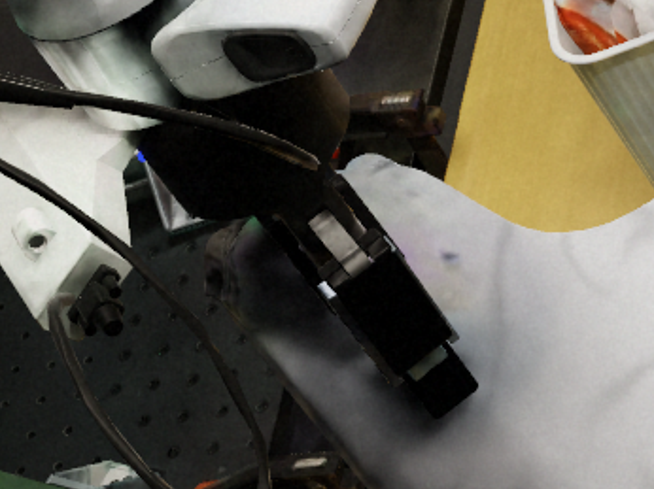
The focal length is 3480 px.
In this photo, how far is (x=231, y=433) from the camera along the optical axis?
1963 millimetres

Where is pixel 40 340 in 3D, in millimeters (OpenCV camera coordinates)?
(-171, 58, 2082)

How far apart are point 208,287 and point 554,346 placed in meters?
0.14

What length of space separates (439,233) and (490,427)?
7.8cm

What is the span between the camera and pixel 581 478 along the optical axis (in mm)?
1346

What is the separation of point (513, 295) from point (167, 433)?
0.67 metres

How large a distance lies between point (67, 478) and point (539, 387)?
0.65 meters

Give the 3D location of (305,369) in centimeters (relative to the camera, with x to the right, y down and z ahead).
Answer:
(-0.8, 4.8, 134.3)

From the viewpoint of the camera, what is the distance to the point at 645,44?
5.899 ft

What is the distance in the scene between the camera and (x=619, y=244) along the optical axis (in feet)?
4.59

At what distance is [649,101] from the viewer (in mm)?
1836

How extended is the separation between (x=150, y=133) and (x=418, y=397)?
15.6 centimetres

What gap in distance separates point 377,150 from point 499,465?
2.429 ft

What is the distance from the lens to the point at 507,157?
2.03 m

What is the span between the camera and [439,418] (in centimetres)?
133.9

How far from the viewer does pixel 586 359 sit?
1.35m

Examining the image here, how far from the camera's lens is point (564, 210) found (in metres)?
1.98

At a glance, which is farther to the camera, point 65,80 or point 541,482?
point 541,482

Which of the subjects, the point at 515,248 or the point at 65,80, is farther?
the point at 515,248

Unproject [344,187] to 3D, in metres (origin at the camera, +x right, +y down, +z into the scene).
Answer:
(0.007, -0.021, 1.298)
